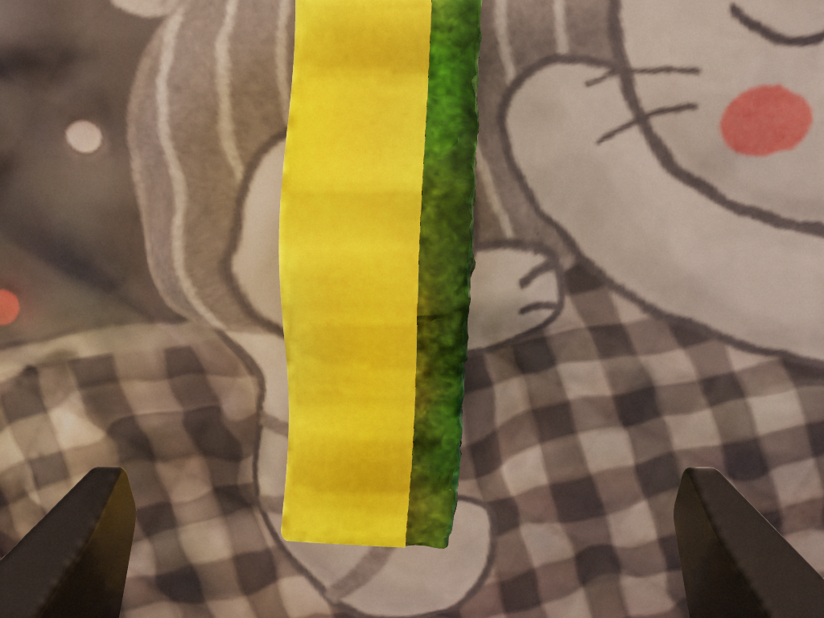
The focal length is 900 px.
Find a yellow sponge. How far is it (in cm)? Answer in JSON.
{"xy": [408, 146], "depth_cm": 13.8}
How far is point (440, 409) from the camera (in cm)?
15.1
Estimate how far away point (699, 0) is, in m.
0.200
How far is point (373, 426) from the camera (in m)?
0.153
